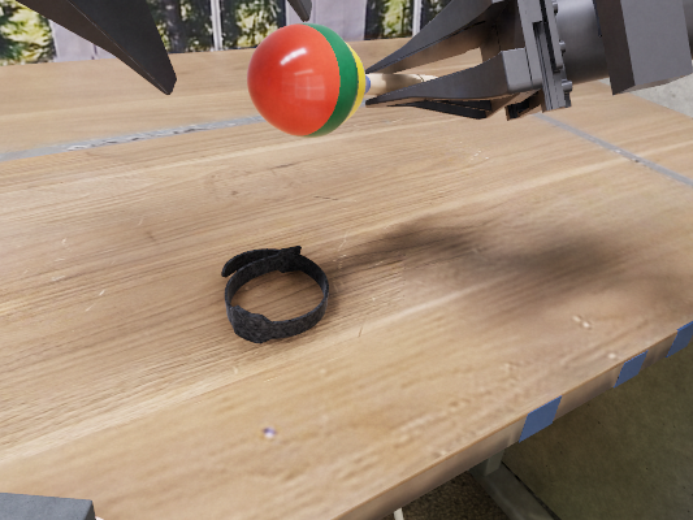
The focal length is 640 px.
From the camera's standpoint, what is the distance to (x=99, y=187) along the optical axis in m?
0.55

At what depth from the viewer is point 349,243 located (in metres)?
0.51

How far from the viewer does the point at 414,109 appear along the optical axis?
2.599ft

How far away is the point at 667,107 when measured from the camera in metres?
0.91

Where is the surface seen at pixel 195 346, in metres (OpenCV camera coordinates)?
(-0.092, 0.053, 0.395)

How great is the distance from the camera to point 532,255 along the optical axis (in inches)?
20.49

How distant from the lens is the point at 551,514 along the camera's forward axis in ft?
4.32

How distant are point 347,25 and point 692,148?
0.56 m

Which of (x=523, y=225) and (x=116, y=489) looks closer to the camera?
(x=116, y=489)

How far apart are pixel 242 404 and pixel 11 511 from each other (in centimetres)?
14.2

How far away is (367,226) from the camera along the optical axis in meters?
0.54

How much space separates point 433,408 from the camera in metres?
0.37

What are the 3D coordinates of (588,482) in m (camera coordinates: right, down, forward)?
(0.468, 0.431, 1.218)

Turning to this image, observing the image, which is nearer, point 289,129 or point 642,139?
point 289,129

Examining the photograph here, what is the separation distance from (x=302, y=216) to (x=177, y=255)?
11.4 centimetres

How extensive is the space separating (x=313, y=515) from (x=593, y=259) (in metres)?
0.34

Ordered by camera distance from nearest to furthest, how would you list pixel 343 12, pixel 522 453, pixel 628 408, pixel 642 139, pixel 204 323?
pixel 204 323 < pixel 642 139 < pixel 343 12 < pixel 628 408 < pixel 522 453

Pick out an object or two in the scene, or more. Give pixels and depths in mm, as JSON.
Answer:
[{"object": "striped maraca", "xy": [311, 64], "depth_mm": 311}]
